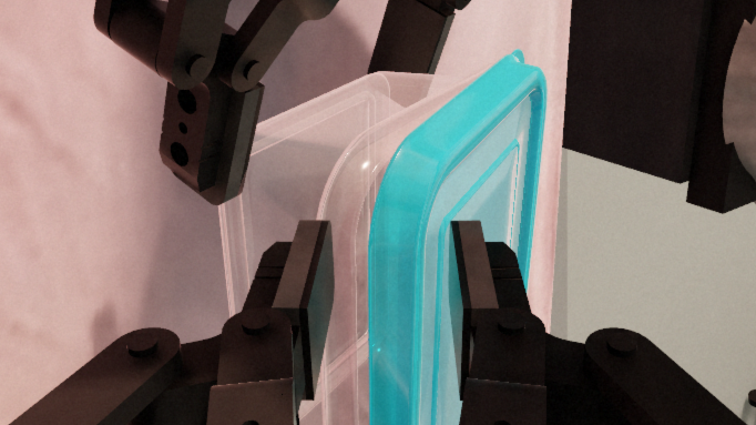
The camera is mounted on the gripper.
Operator: Camera view: point x=705, y=143 left or right of the gripper?
Robot: Right
Operator: Camera view: point x=739, y=142 left or right of the gripper?
Robot: Right
Operator: What's the approach distance from the fingertips to point x=739, y=142?
Robot: 30.3 centimeters
